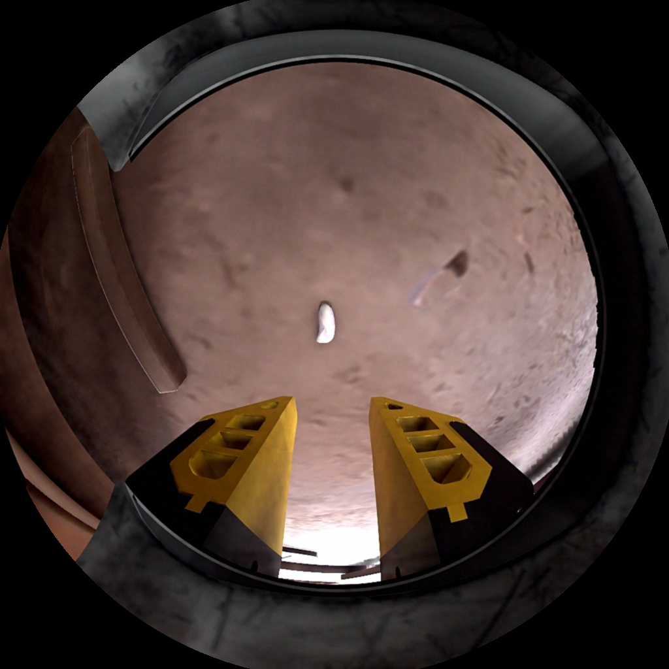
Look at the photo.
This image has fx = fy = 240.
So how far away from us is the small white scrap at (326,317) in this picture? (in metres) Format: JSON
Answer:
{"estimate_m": 0.137}
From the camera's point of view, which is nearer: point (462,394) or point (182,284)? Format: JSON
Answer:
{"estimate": "point (182,284)"}
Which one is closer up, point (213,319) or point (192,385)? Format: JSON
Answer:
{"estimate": "point (213,319)"}
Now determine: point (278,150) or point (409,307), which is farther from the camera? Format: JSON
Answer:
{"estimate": "point (409,307)"}
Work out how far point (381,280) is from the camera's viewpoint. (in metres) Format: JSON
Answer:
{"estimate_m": 0.131}
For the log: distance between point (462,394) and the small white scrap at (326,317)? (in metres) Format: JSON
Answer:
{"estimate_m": 0.132}
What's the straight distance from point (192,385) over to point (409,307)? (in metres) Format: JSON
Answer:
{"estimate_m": 0.178}
